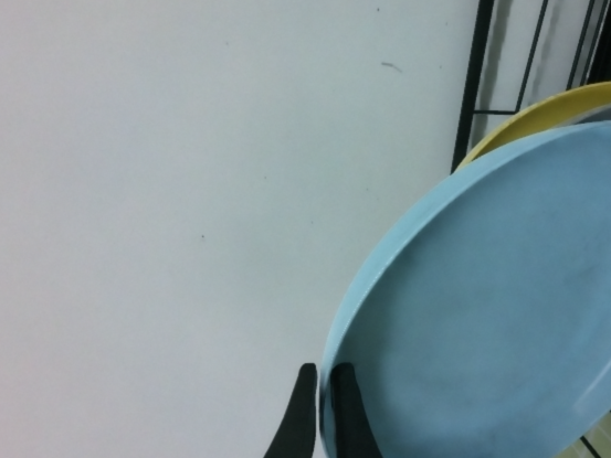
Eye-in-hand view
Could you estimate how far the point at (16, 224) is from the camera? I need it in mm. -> about 340 mm
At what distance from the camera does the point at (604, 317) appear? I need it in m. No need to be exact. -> about 0.17 m
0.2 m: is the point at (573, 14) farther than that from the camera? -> yep
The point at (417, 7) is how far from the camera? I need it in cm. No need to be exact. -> about 28 cm
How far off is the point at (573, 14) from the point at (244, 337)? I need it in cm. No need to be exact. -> about 46 cm
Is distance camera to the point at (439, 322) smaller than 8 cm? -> nope
